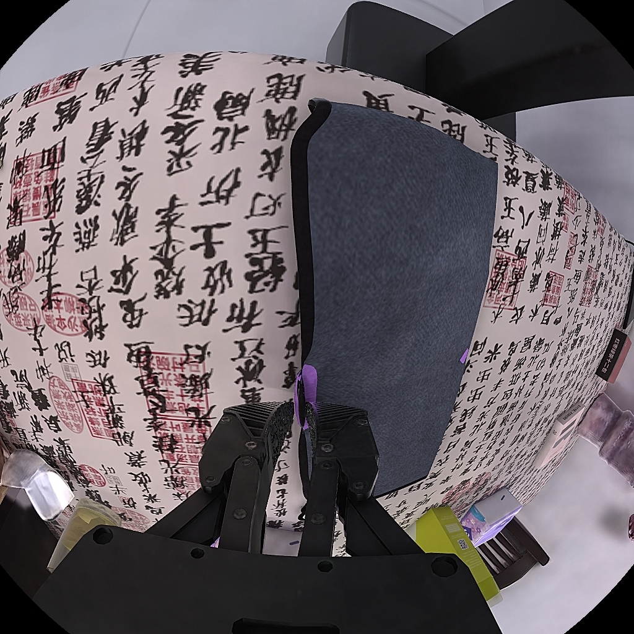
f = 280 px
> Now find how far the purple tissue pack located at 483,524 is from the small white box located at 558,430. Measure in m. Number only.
0.212
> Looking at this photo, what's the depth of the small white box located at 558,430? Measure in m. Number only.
0.328
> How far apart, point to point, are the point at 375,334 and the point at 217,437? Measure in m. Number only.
0.099
